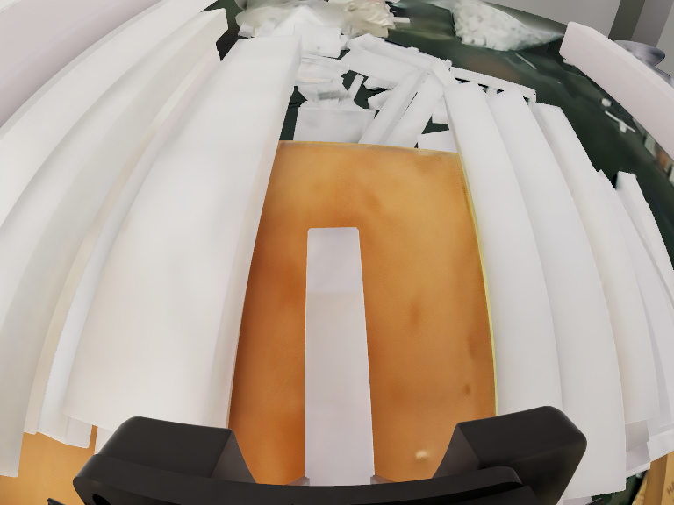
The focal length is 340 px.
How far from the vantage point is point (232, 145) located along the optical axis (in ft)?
0.800

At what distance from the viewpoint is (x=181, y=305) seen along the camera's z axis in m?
0.167

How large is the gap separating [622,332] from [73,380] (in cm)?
45.6

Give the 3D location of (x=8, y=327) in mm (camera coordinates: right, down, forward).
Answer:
(-140, 32, 91)

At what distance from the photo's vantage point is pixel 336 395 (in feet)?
0.455

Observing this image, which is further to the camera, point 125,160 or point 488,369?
point 488,369

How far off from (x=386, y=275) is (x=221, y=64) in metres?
0.315

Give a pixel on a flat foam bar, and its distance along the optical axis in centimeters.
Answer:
(134, 329), 15.8 centimeters

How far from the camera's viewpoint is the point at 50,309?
0.392 ft

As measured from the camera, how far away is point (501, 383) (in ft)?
0.701

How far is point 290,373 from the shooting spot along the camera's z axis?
0.205 metres

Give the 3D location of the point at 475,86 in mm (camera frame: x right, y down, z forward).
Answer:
(188, -226, 391)

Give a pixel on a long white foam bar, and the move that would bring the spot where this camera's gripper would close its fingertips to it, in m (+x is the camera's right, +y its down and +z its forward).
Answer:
[591, 53], offset (0.295, -0.335, 0.131)

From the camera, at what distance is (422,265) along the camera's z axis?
0.252m

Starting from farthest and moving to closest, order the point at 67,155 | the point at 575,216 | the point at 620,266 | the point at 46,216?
1. the point at 620,266
2. the point at 575,216
3. the point at 67,155
4. the point at 46,216

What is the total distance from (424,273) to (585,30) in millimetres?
360

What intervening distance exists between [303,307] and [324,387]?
9.6cm

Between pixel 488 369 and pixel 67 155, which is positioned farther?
pixel 488 369

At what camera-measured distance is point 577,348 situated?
0.717 ft
